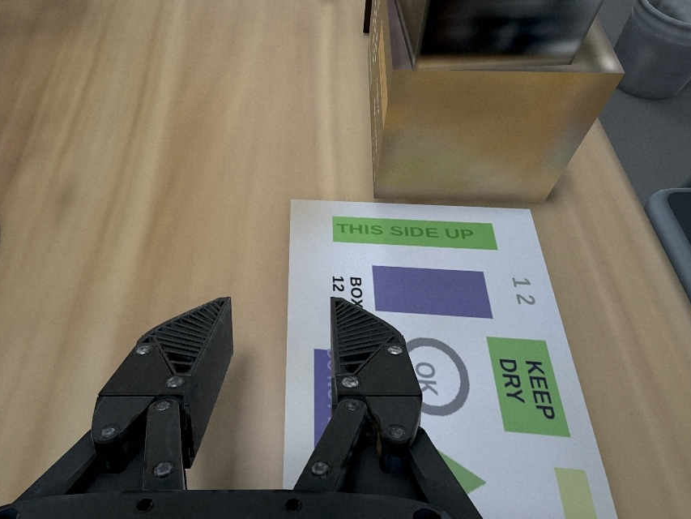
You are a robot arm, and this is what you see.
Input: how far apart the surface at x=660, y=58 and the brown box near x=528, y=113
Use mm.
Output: It's about 1479 millimeters.
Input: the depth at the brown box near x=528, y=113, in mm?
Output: That's 237 millimeters.
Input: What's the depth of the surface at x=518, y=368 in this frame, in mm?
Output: About 236 millimeters.
